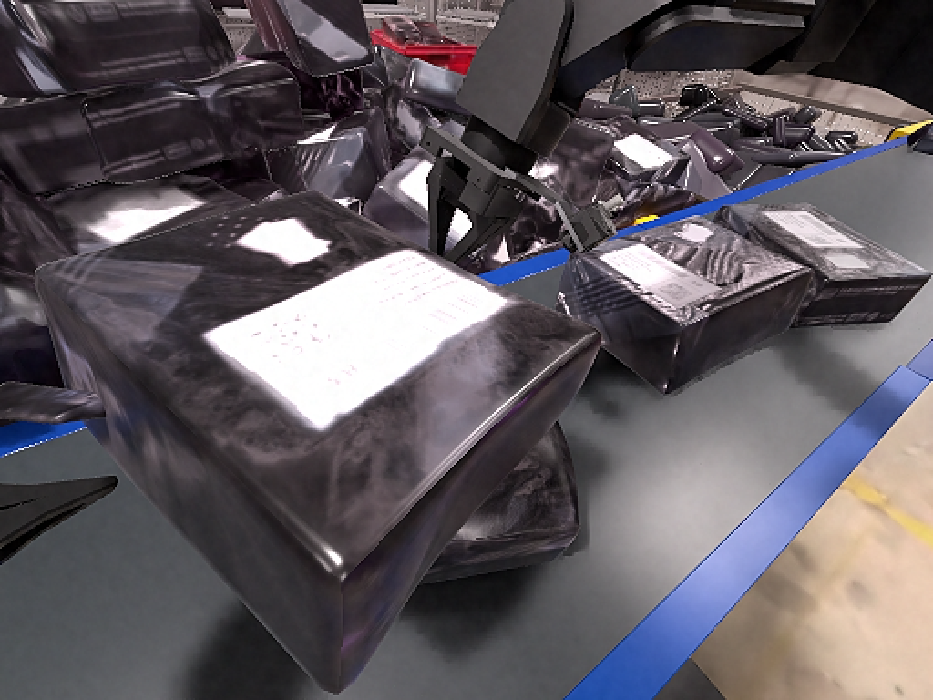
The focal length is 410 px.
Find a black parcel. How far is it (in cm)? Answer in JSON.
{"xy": [299, 432], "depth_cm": 18.8}
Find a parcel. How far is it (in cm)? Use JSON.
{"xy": [248, 90], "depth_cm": 67.4}
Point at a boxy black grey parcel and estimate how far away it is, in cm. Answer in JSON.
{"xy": [693, 272], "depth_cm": 62.6}
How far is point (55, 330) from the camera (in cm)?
27.0
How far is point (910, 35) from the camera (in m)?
0.332
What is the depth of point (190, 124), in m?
0.630
